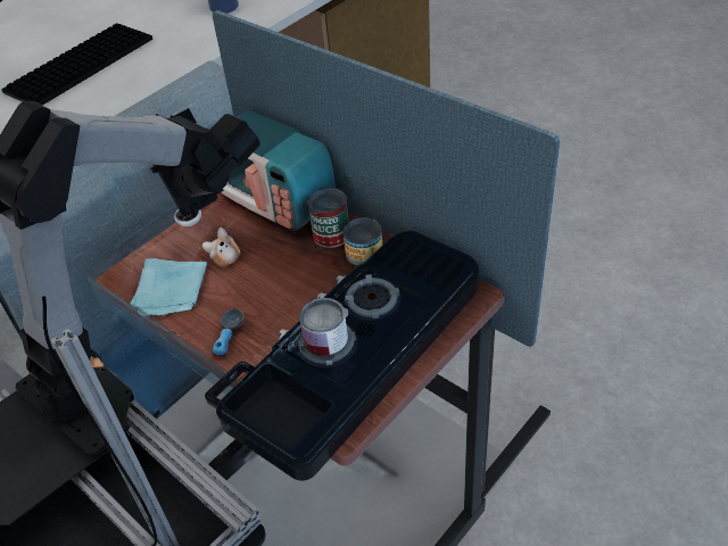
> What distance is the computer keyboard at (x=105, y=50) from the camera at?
around 1.96 m
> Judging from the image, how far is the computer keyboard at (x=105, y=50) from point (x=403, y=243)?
around 1.05 m
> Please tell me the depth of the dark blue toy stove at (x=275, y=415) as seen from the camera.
around 1.14 m
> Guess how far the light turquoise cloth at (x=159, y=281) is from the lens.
around 1.36 m
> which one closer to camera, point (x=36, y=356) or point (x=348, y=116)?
point (x=36, y=356)
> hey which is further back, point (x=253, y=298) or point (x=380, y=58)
point (x=380, y=58)
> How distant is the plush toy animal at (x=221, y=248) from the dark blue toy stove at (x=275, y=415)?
around 0.36 m
